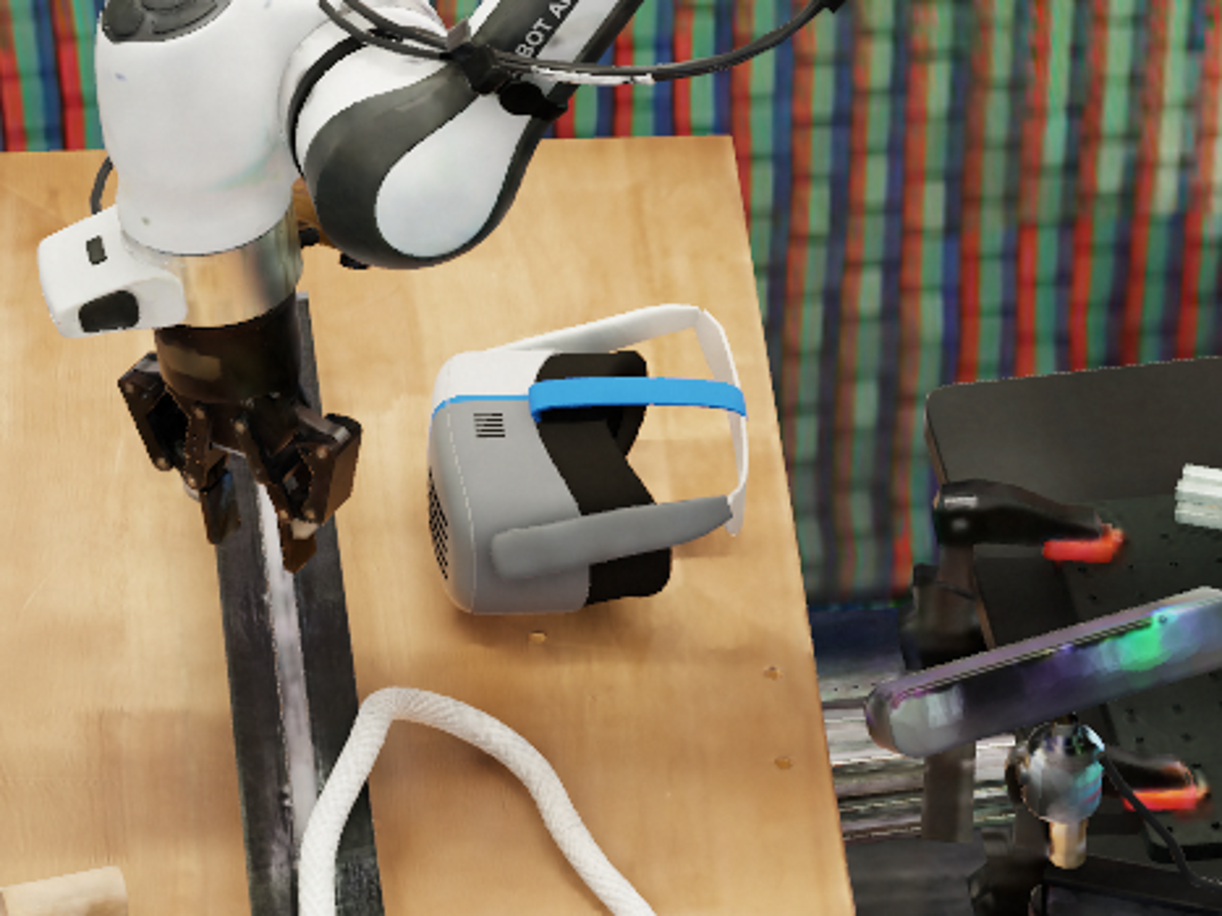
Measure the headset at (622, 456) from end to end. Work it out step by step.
True size ≈ 18.2 cm
Opposite edges: (426, 496), (745, 432)
Size in the image = √((745 - 426)² + (496 - 432)²) = 325 px
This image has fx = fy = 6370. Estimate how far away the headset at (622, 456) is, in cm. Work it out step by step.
Depth = focal length · true size / size in the image = 6370 · 18.2 / 325 = 356.7 cm
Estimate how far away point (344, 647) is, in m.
3.392
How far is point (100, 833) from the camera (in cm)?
334.6
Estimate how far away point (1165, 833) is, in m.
2.721
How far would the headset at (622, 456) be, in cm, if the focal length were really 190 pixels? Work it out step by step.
Depth = focal length · true size / size in the image = 190 · 18.2 / 325 = 10.6 cm
